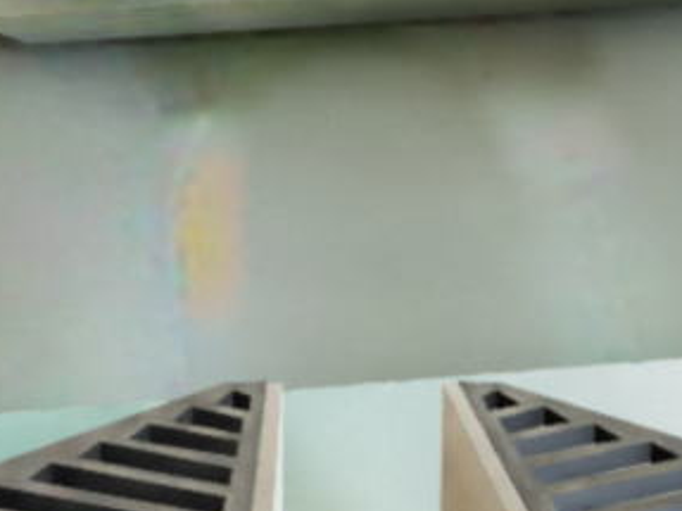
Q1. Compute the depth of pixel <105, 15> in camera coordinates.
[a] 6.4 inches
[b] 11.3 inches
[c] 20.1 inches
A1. a

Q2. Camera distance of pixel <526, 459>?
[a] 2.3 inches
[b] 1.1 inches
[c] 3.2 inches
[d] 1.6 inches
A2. c

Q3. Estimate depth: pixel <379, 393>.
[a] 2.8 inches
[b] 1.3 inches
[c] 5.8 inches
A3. c

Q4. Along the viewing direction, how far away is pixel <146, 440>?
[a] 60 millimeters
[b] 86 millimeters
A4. b

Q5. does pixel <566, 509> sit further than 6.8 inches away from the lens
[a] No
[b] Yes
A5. a

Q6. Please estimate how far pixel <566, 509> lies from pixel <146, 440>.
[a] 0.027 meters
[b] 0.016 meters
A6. a

